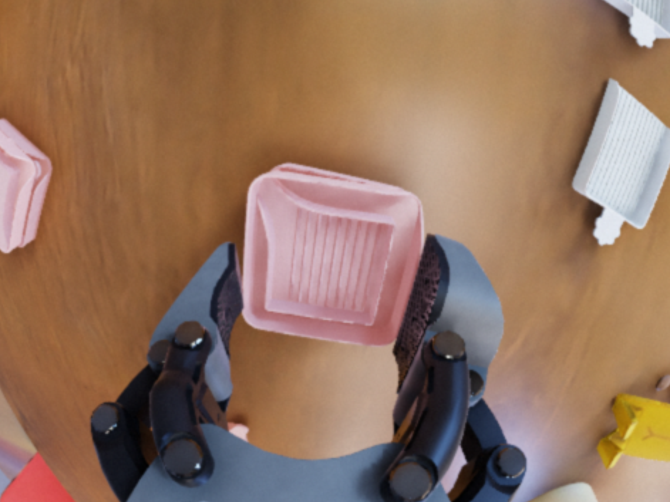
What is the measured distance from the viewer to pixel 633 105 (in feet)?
0.41

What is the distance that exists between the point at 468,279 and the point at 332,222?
0.183 ft

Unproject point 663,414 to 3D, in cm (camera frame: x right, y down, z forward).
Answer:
(24.7, 12.4, 16.6)

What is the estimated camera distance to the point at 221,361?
91 mm

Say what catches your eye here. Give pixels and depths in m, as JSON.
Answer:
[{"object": "yellow rabbit stand", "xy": [649, 431], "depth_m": 0.181}, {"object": "white tray", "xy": [618, 140], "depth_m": 0.131}]

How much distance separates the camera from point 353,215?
118 millimetres

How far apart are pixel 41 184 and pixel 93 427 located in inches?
5.90

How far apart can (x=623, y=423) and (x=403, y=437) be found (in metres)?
0.24

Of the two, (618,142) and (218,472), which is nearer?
(218,472)

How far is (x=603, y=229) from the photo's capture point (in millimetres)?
138

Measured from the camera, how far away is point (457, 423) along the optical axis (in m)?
0.06

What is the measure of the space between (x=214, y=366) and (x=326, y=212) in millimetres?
60

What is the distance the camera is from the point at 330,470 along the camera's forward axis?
0.06 metres

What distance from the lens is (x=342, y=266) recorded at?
131 millimetres

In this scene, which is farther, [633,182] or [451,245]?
[633,182]

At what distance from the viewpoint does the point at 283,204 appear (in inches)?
4.87

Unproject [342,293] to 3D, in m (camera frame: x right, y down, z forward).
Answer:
(0.003, 0.016, 0.137)
